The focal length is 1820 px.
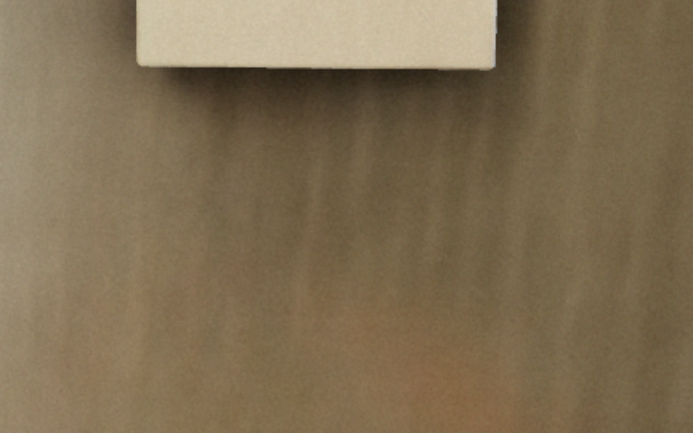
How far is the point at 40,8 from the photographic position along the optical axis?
0.529 ft

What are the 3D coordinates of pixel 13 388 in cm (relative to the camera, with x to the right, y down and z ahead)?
(-3.0, 1.6, 16.5)

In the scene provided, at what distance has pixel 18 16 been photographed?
0.161 metres

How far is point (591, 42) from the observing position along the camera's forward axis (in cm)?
16.2

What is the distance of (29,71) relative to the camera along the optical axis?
162mm

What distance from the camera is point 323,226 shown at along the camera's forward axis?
0.537ft

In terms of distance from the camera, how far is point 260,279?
164mm

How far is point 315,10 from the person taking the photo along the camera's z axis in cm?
14.6

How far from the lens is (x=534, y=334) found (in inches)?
6.49

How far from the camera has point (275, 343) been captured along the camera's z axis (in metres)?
0.165
